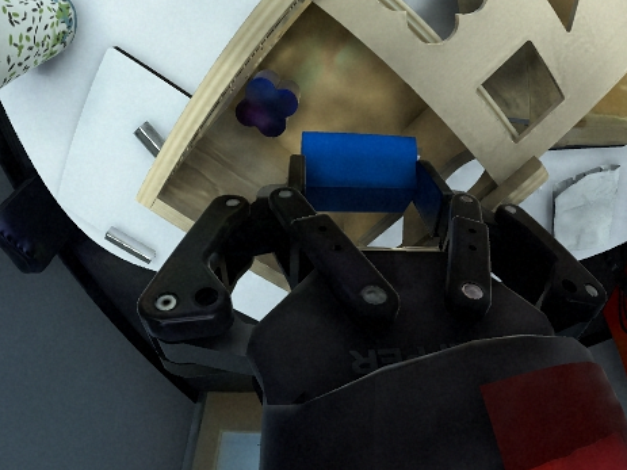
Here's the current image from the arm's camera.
Is the silver metal bar located at (x=113, y=232) sitting left or right of the fingertips?
Options: left | right
left

Q: lateral offset of the white folded cloth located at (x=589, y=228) from the end effector's fingertips.
Options: 0.31 m left | 0.31 m right
0.31 m right

Along the approach direction, how far is the silver metal bar located at (x=113, y=232) past the fingertips?
Options: 0.07 m | 0.34 m | 0.12 m | 0.20 m
0.12 m

how far r the fingers from the dark blue clover block located at (x=267, y=100)
Options: 0.28 m | 0.09 m | 0.16 m
0.09 m

